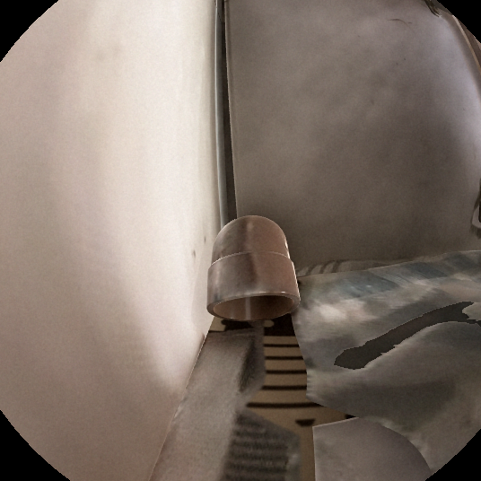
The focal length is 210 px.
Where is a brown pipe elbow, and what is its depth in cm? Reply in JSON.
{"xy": [248, 248], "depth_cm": 7.4}
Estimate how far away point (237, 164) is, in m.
0.126
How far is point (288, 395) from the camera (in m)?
0.055
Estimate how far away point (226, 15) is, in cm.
10.0
